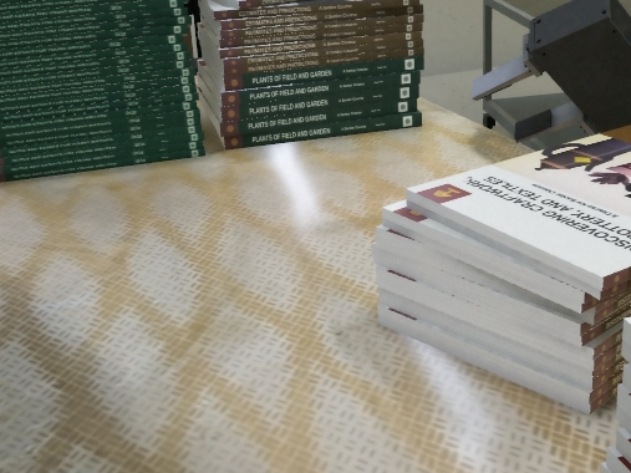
- Estimate how far from the lens the green schoolbook at column 181, row 81 is.
- ~1260 mm
- What distance is pixel column 186, row 197 from the camera at?
- ~1162 mm
- I'd like the distance from the camera to pixel column 151, row 319.
- ~889 mm
- Between pixel column 182, row 367 and pixel column 59, row 50, what's closest to the camera?
- Pixel column 182, row 367
- please estimate depth for pixel column 122, row 188
- ~1202 mm
- Which is further into the scene, pixel column 270, row 286 or pixel column 46, row 172?
- Pixel column 46, row 172
